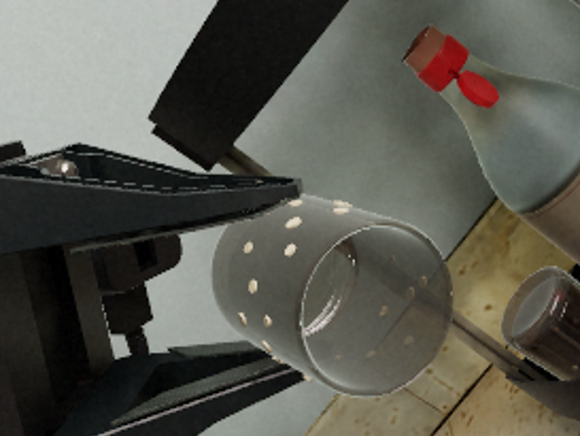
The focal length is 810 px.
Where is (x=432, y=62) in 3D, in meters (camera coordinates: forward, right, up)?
(0.452, 0.081, 0.088)

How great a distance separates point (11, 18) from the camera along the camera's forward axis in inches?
23.49

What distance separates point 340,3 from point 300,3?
0.061 ft

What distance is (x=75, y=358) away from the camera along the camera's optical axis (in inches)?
10.38

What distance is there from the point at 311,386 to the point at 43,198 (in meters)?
0.494

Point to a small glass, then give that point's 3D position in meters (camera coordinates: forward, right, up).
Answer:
(290, 303), at (0.187, 0.000, -0.019)

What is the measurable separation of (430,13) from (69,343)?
0.412m

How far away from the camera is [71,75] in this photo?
607 millimetres

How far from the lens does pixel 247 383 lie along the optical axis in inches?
8.93

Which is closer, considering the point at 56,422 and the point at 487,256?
the point at 56,422

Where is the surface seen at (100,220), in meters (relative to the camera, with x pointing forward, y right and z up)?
(0.212, -0.047, 0.000)

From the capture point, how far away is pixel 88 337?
0.870 feet

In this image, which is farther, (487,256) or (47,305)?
(487,256)

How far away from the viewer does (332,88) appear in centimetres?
60.4

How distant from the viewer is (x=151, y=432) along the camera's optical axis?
223mm

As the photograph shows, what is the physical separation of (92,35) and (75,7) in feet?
0.072

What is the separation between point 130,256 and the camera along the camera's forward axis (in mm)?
308
